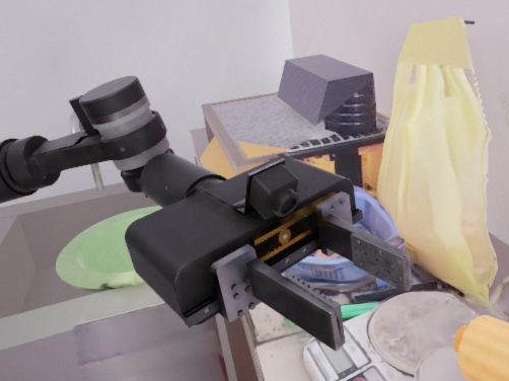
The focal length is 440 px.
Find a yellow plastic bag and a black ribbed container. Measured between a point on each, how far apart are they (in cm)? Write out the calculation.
Yellow plastic bag: at (449, 143), depth ≈ 60.0 cm
Black ribbed container: at (351, 93), depth ≈ 82.1 cm
Offset in the image plane ≈ 14.3 cm
Depth offset = 82.1 - 60.0 = 22.1 cm
Total distance = √(offset in the image plane² + depth offset²) = √(14.3² + 22.1²) = 26.3 cm
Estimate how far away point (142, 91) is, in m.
0.406
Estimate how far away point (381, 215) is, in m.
0.716
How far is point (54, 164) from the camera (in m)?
0.419
